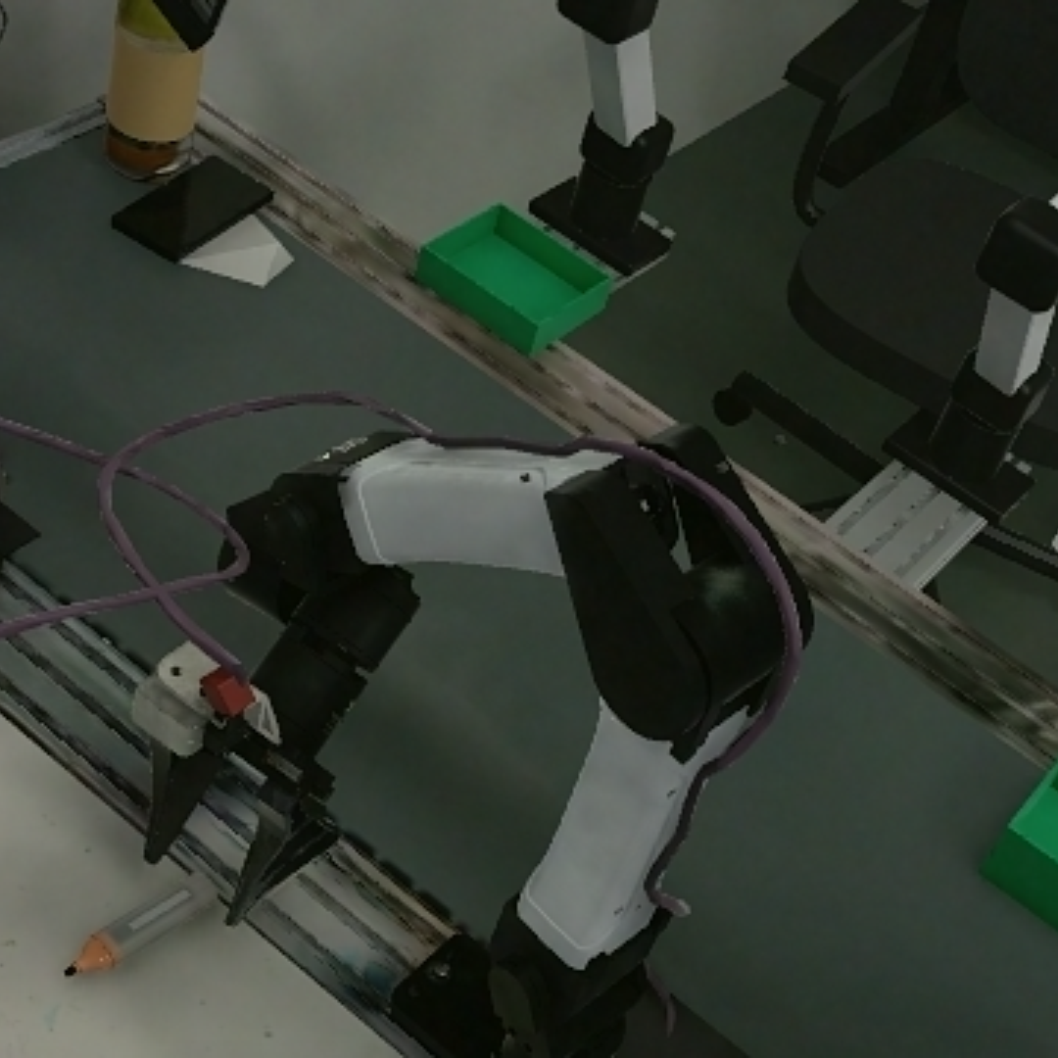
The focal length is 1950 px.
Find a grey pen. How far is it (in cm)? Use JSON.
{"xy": [121, 933], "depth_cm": 115.4}
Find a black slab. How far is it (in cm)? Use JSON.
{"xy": [160, 213], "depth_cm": 164.1}
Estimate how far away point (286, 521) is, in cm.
104.0
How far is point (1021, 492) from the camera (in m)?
1.673
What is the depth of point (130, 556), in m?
0.984
